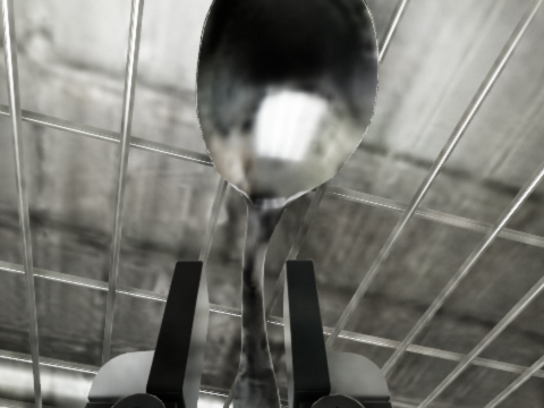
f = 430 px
depth reading for the steel spoon near x=303, y=73: 9.6 cm
the spot at x=171, y=289/the spot at x=110, y=127 closer to camera: the spot at x=171, y=289
estimated depth of the spot at x=439, y=342: 19.1 cm
depth reading for the spot at x=411, y=65: 12.4 cm
Euclidean distance the spot at x=190, y=249 to the steel spoon near x=303, y=73: 9.0 cm
proximity winner the spot at x=112, y=351 vs the spot at x=190, y=249: the spot at x=190, y=249
